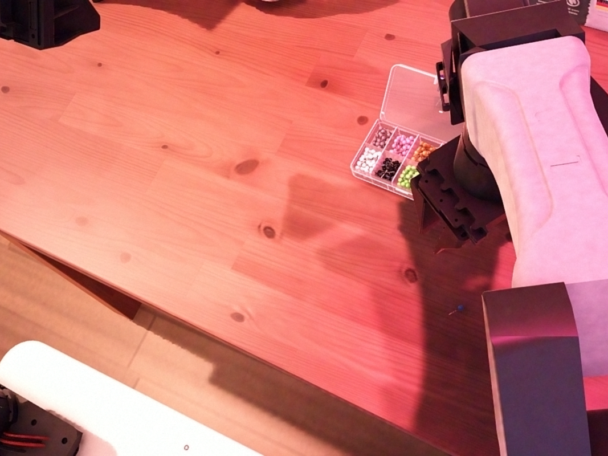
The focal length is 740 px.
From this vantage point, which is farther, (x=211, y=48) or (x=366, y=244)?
(x=211, y=48)

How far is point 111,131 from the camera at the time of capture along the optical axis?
88.3 cm

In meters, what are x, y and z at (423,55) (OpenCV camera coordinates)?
(0.133, -0.193, 0.828)

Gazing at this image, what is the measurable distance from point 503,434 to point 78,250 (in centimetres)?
64.8

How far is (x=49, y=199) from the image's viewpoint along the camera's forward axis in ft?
2.831

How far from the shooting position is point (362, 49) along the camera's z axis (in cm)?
85.0

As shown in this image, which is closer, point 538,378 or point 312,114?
point 538,378

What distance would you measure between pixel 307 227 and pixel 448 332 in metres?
0.183

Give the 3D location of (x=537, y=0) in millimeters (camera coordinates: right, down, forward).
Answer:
(251, -245, 797)

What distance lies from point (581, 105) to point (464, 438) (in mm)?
389

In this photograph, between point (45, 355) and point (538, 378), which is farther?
point (45, 355)

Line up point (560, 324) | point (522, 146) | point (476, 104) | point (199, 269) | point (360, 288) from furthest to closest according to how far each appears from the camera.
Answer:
point (199, 269)
point (360, 288)
point (476, 104)
point (522, 146)
point (560, 324)

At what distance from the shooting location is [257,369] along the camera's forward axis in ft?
4.927

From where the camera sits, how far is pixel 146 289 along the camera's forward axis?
0.785m

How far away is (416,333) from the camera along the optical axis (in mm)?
701

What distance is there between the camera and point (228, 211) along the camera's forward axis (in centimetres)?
80.2

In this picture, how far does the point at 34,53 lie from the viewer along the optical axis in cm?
96.7

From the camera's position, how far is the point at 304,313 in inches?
28.91

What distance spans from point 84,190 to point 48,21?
336 mm

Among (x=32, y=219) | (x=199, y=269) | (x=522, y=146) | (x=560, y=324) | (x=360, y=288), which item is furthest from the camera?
(x=32, y=219)

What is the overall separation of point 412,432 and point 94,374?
0.317m

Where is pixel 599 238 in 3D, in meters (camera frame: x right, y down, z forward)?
(0.112, 0.004, 0.281)

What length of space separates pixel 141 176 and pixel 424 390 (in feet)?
1.310
